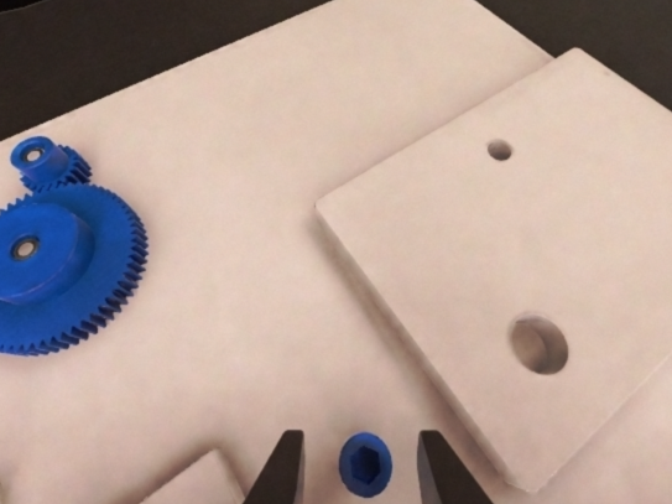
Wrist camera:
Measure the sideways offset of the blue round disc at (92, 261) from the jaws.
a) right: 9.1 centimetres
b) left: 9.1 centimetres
b
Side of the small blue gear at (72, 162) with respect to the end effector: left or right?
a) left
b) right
a
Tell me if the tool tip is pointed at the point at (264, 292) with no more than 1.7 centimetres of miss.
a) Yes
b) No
b
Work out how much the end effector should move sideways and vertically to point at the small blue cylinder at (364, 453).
right: 0.2 centimetres, then down: 1.3 centimetres
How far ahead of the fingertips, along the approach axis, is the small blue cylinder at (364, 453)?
0.9 centimetres
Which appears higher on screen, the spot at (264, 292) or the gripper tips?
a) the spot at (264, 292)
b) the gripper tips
a
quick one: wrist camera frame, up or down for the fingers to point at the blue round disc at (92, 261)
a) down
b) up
b
